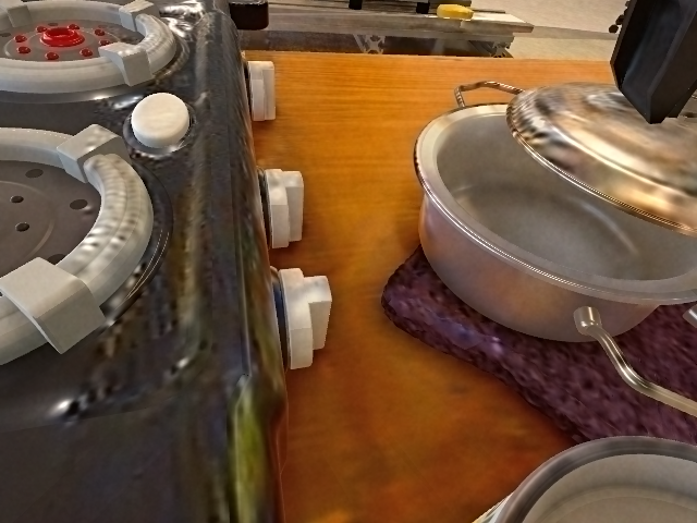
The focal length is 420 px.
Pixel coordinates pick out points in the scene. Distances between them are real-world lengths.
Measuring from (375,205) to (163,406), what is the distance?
13.2cm

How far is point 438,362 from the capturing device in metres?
0.134

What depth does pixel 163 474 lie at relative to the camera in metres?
0.065

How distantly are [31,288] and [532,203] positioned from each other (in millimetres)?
177

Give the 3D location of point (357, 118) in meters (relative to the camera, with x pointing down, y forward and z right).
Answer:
(-0.082, 0.240, 0.005)

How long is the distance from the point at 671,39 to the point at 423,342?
111 mm

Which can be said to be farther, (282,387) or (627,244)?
(627,244)

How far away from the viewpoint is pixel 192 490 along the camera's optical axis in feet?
0.209

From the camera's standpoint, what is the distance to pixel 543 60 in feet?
1.117

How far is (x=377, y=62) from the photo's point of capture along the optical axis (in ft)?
0.984

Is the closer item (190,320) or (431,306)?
(190,320)

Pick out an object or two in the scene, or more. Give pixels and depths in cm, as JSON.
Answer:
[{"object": "white stove button", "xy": [159, 116], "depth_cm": 13.4}]

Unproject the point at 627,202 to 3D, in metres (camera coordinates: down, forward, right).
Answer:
(-0.015, 0.107, 0.072)

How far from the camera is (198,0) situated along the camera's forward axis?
8.70 inches

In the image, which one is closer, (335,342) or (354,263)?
(335,342)

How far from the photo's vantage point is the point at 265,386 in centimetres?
7.9

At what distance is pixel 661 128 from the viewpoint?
0.391 ft

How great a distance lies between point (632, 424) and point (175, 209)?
0.449 ft
